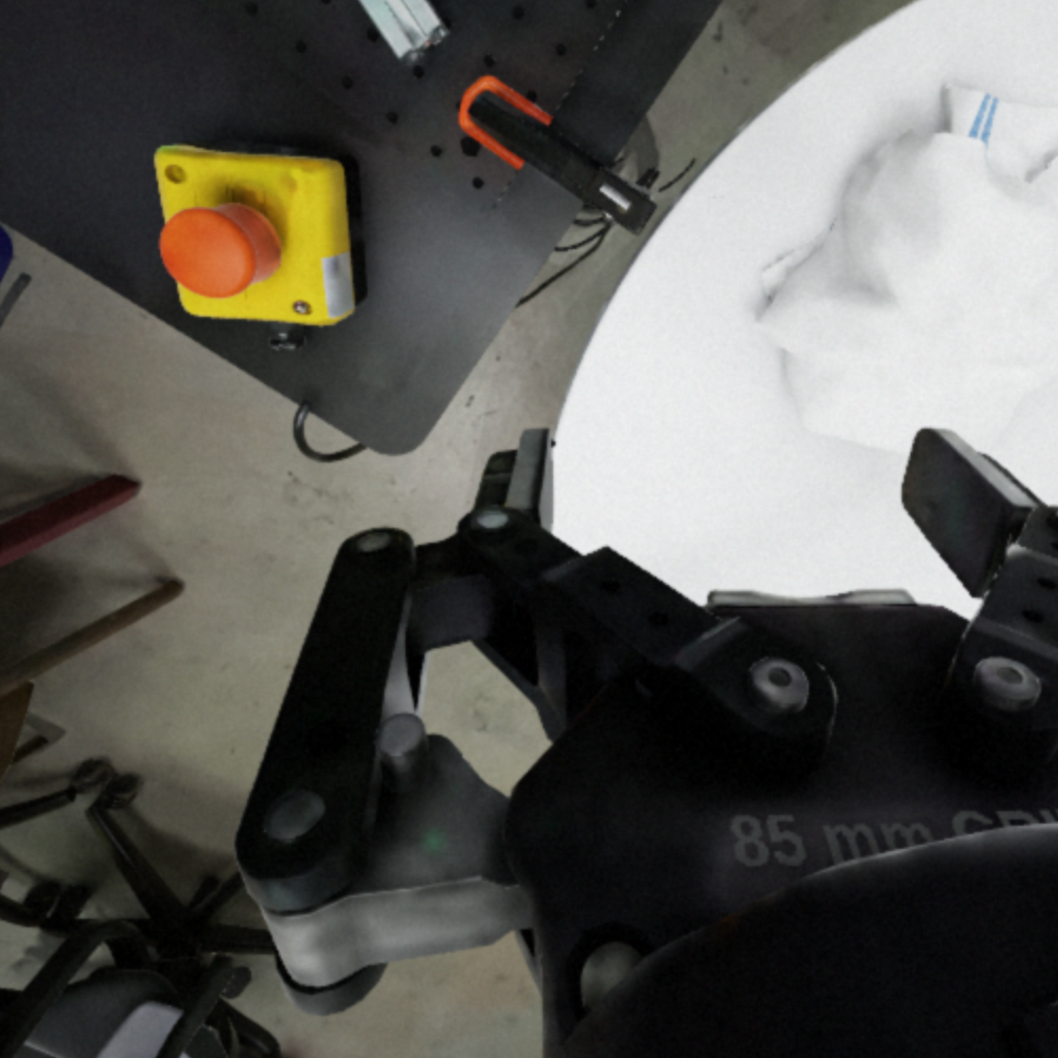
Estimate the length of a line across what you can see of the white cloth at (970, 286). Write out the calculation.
Real size ≈ 18.5 cm
Edge pixels: (857, 167), (1054, 375)
Apparent size = sqrt((1054 - 857)^2 + (375 - 167)^2) = 286 px
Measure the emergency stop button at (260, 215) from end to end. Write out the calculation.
Real size ≈ 9.9 cm
Edge pixels: (255, 143), (269, 343)
Apparent size = sqrt((269 - 255)^2 + (343 - 143)^2) = 200 px
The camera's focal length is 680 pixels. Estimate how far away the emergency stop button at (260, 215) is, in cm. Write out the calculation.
Depth = focal length * real size / apparent size = 680 * 9.9 / 200 = 33.7 cm
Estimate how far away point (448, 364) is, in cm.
40.5
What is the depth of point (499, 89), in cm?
33.0
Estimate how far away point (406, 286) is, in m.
0.387
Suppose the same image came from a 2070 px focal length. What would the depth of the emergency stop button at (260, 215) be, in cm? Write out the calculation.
Depth = focal length * real size / apparent size = 2070 * 9.9 / 200 = 102.5 cm
